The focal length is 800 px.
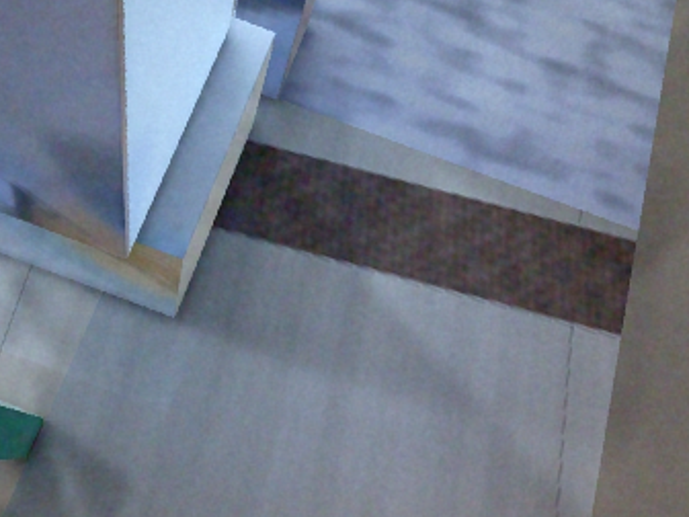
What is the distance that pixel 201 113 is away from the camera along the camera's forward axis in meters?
0.99

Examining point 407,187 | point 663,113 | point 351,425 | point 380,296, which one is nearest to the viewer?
point 351,425

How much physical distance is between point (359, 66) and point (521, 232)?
380 millimetres

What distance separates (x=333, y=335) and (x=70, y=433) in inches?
15.49

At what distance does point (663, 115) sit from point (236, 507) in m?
0.96

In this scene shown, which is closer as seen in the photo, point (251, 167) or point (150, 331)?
point (150, 331)

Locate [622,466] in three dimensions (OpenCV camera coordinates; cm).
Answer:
(37.0, 28.1, 114.1)

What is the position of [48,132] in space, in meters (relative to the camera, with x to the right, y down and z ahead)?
(-0.258, -0.110, 0.673)

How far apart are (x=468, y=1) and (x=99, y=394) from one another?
3.076ft

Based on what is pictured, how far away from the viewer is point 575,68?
146.1cm

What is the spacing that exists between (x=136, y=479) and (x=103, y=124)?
0.57 meters

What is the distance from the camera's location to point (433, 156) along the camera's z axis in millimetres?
1327

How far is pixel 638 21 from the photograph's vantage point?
1535 mm

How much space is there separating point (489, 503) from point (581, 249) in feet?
1.43

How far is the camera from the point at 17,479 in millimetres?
996

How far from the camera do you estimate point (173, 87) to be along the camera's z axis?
795mm

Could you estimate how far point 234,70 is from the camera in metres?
1.03

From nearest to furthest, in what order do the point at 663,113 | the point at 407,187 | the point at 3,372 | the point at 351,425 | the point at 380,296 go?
the point at 3,372 < the point at 351,425 < the point at 380,296 < the point at 407,187 < the point at 663,113

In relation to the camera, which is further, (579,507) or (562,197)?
(562,197)

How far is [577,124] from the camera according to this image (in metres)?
1.42

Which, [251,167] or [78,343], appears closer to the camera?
[78,343]

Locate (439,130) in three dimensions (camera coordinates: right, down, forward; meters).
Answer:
(0.153, -0.210, 1.349)

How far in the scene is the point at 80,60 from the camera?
1.841 ft
